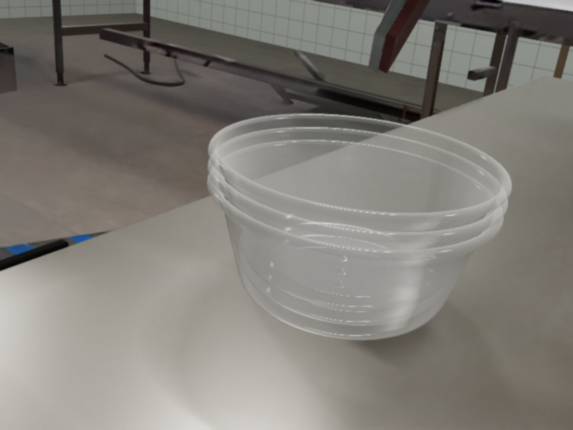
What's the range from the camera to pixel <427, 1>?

Its depth is about 213mm.

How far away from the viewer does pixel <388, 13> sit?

192mm from the camera.

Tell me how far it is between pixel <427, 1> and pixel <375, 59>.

~29mm

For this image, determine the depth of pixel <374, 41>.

Close to 196mm.

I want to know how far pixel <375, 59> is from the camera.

Its depth is about 206mm.

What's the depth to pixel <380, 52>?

About 200mm.

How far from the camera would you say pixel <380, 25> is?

Somewhere near 191mm.

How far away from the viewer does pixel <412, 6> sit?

The camera is 193mm from pixel <412, 6>.

